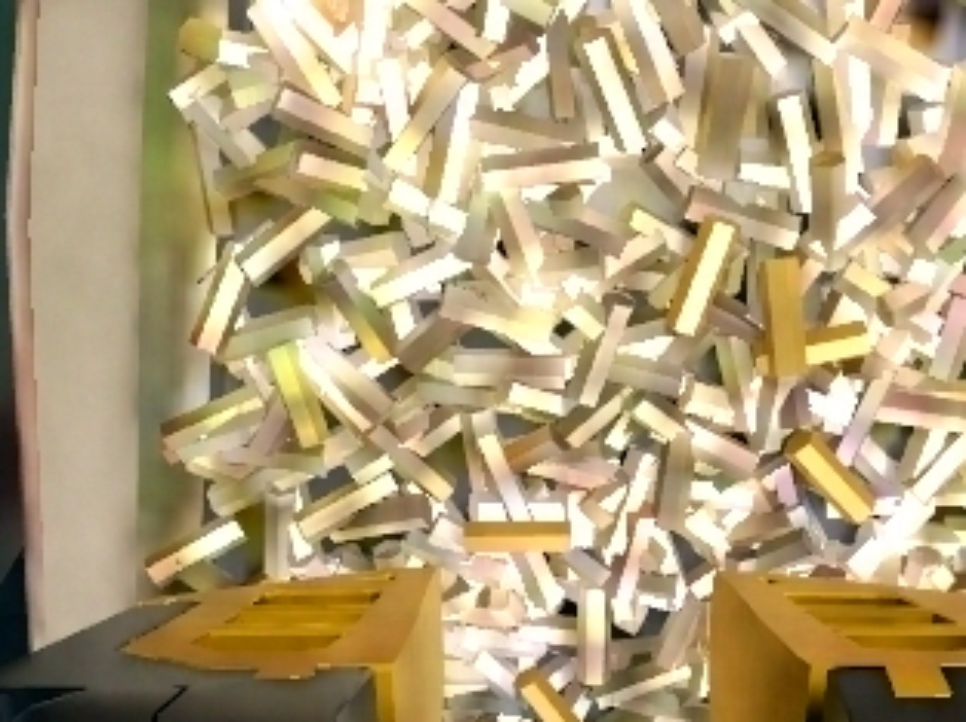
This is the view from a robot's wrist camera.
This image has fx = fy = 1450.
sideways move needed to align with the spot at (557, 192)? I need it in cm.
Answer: 0.2 centimeters to the left
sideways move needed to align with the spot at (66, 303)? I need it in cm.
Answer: 5.5 centimeters to the left
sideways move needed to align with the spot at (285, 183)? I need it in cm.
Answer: 3.3 centimeters to the left
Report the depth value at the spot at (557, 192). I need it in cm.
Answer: Approximately 16.1 centimeters
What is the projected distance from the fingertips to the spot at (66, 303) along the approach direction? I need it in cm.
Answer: Approximately 1.1 centimeters
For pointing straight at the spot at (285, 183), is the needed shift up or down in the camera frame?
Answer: Up
